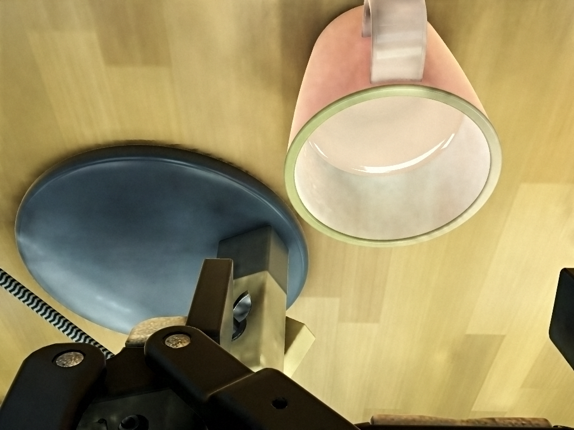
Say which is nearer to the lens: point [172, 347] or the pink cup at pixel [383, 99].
Point [172, 347] is closer to the camera.

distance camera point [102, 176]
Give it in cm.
Point [102, 176] sits about 26.5cm away.

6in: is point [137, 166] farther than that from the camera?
yes

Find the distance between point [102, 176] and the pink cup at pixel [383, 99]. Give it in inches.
About 5.2in apart.

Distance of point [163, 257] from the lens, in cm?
Maybe 30.1cm.

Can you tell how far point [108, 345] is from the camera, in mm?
384mm, roughly.

